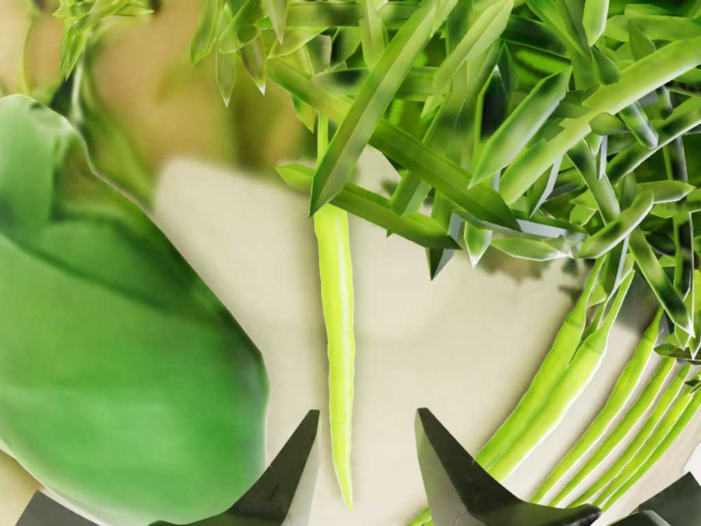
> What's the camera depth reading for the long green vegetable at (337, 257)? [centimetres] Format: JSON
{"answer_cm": 14.7}
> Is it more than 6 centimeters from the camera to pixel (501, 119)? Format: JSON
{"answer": true}
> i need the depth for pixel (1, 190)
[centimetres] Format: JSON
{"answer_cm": 10.4}
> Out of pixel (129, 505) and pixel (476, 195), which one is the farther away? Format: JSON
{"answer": "pixel (129, 505)"}
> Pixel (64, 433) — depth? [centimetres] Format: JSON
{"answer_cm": 11.9}
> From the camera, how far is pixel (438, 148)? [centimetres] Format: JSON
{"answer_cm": 9.9}
